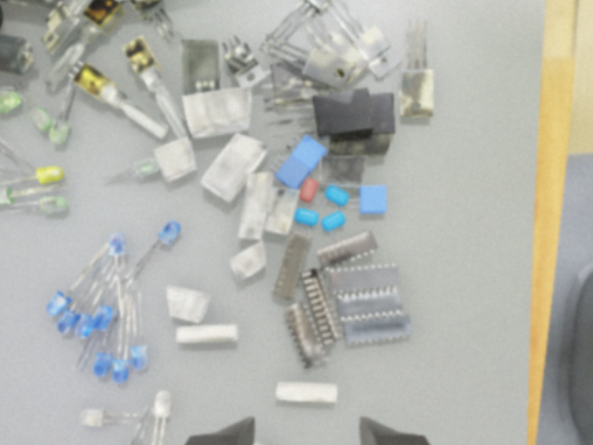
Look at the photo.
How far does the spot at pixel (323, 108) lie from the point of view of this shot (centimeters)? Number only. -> 19.0
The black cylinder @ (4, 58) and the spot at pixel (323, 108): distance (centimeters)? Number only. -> 11.8
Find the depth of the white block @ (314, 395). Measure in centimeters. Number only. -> 18.2
